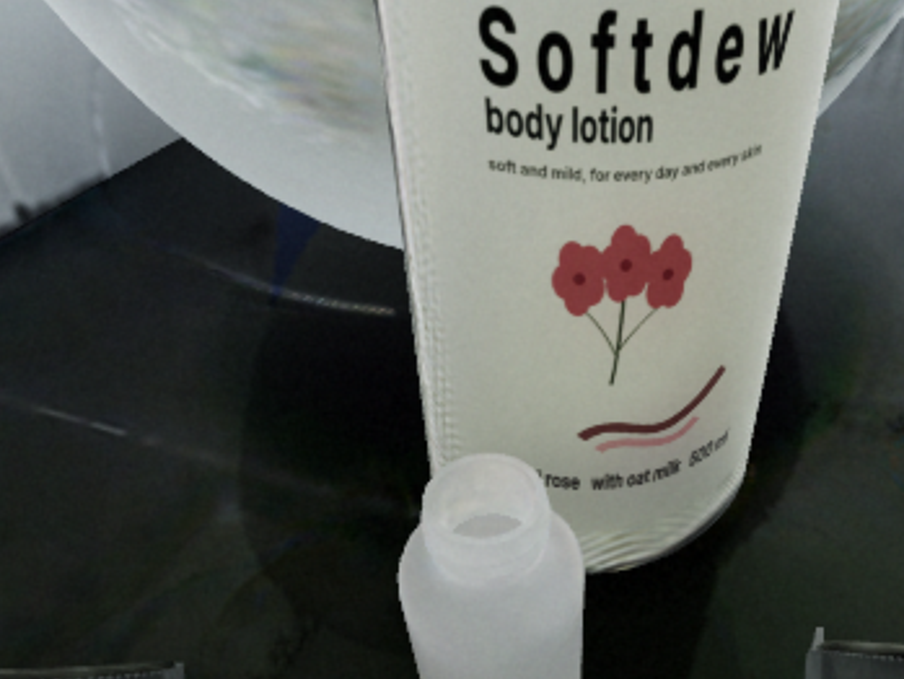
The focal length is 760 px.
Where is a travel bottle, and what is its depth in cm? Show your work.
Position in the image: (508, 654)
Edges: (409, 632), (582, 632)
Apparent span = 582 - 409 = 173 px
True span ≈ 3.0 cm
Distance = focal length × true span / apparent span = 760 × 3.0 / 173 = 13.2 cm
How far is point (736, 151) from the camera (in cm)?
13.5
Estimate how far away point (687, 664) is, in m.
0.194
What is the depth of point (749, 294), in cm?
16.3
